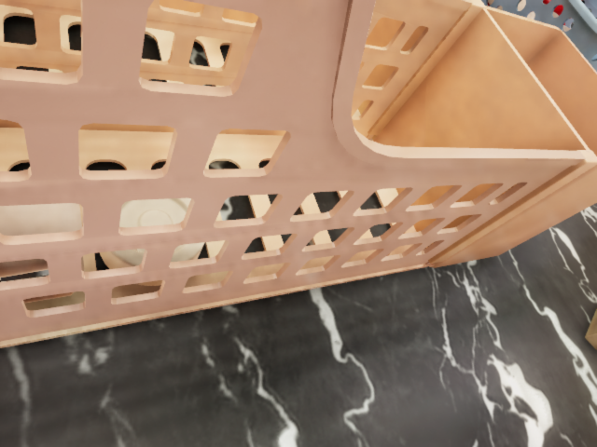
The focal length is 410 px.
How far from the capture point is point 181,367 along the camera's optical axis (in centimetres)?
13.9

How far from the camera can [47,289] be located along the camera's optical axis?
0.10 m

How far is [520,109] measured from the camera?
160mm

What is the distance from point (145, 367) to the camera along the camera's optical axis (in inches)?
5.29

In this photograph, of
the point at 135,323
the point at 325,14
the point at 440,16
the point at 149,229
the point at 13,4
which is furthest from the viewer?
the point at 440,16

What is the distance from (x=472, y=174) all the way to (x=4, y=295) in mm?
126

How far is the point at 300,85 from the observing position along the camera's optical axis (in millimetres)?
64

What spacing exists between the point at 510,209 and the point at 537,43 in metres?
0.10

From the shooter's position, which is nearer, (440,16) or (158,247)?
(158,247)

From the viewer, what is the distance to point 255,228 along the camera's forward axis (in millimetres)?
105

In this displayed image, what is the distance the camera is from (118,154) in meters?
0.17

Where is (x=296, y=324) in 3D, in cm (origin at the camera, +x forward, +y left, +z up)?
(16.4, 0.1, -4.1)

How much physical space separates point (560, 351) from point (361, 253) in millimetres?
127

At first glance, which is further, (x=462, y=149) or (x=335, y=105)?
(x=462, y=149)

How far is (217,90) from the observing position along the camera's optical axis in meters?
0.06

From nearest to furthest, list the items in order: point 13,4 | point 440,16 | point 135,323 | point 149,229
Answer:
point 149,229, point 13,4, point 135,323, point 440,16

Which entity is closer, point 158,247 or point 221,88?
point 221,88

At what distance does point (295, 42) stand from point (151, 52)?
179mm

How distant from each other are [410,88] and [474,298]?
0.11 m

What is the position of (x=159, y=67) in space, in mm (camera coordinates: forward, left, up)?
(149, 51, 57)

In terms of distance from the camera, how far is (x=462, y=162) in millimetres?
107

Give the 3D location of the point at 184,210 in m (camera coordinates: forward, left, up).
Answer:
(0.149, 0.042, 0.005)

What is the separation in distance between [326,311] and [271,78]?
127mm
